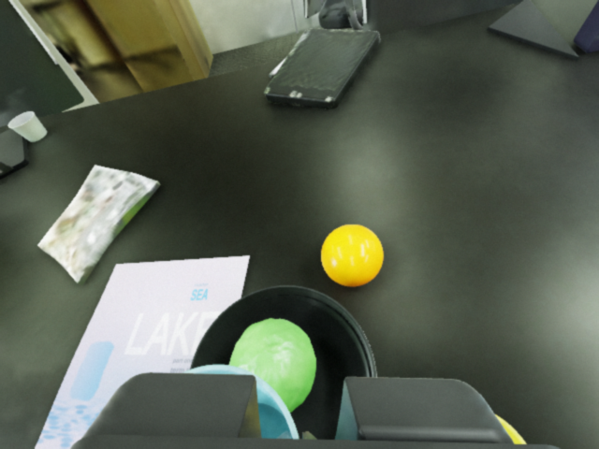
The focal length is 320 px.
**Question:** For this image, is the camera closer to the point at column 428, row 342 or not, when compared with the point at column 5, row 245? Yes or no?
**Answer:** yes

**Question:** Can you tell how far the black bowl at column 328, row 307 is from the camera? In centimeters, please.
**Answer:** 31.6 cm

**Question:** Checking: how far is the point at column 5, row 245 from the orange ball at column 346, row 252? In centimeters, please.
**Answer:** 64.7 cm

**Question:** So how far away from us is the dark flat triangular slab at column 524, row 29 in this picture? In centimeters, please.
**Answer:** 65.0 cm

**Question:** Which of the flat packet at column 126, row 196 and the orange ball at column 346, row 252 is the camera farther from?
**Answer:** the flat packet

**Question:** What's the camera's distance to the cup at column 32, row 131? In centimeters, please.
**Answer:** 79.5 cm

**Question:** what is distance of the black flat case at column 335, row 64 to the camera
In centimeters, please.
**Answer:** 69.5 cm

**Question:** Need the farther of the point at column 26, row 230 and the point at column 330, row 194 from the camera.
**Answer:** the point at column 26, row 230

